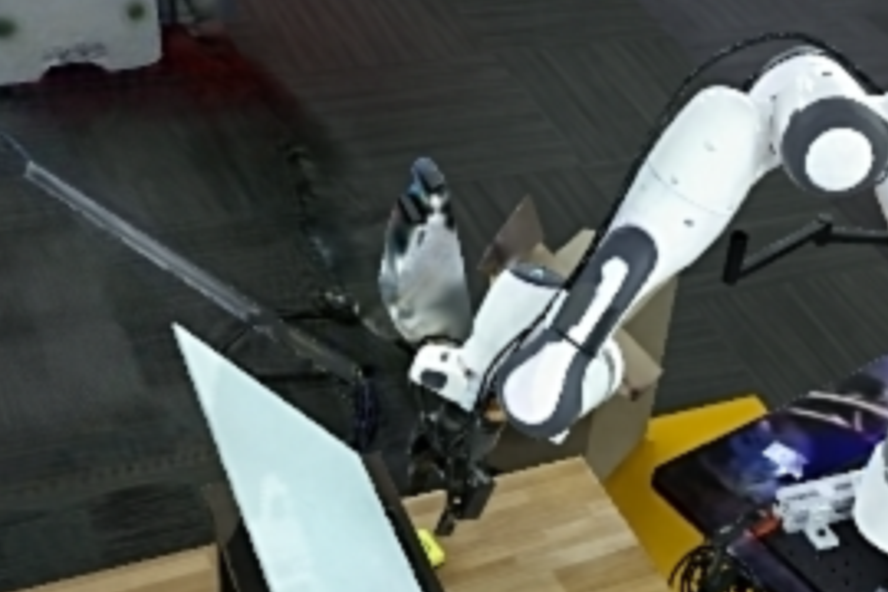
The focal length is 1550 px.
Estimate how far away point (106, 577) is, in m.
1.834
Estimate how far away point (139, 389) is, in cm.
316.4
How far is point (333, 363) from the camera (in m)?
3.306
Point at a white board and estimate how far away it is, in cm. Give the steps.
Pixel: (307, 488)
Edge pixels: (227, 556), (380, 502)
Size in pixels = sqrt((380 - 227)**2 + (556 - 502)**2) = 162 px
Physical size ~ 16.9 cm
Distance from the camera = focal length * physical size / size in pixels = 1550 * 16.9 / 162 = 161.7 cm
